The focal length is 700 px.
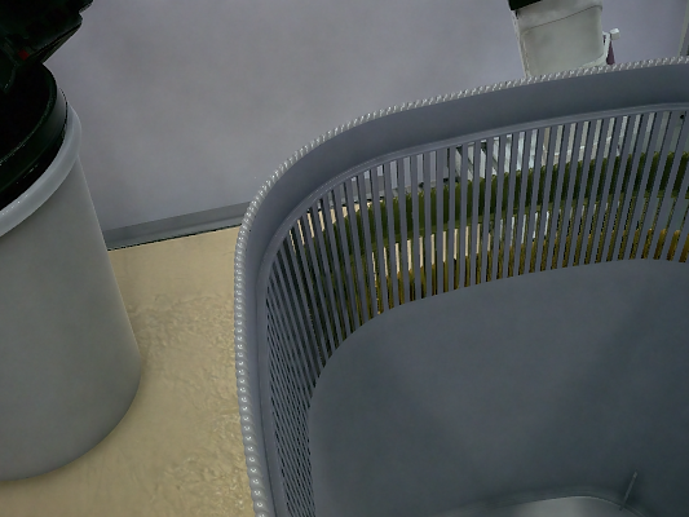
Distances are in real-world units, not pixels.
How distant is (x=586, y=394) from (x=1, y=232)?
365 mm

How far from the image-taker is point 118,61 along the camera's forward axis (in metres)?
0.747

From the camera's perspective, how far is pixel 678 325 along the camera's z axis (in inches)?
13.92

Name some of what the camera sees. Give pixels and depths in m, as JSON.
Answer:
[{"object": "grey container", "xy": [556, 381], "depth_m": 0.389}, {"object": "grey bin", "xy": [5, 393], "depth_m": 0.517}]

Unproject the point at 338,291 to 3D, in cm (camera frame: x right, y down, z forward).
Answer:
(-0.3, 1.4, 29.4)

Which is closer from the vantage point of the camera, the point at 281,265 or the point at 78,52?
the point at 281,265

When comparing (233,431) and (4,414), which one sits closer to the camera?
(4,414)

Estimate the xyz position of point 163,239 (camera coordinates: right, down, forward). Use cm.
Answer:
(-21.9, -2.3, 84.2)

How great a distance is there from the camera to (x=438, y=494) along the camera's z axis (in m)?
0.437

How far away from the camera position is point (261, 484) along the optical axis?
15.6 centimetres

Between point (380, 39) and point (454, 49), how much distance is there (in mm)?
91

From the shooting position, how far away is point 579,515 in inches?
17.64

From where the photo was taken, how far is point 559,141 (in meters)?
0.520

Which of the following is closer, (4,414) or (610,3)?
(4,414)

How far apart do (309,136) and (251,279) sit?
649 mm

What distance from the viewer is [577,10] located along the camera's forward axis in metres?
0.441

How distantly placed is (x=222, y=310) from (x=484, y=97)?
0.507 m

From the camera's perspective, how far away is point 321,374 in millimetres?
300
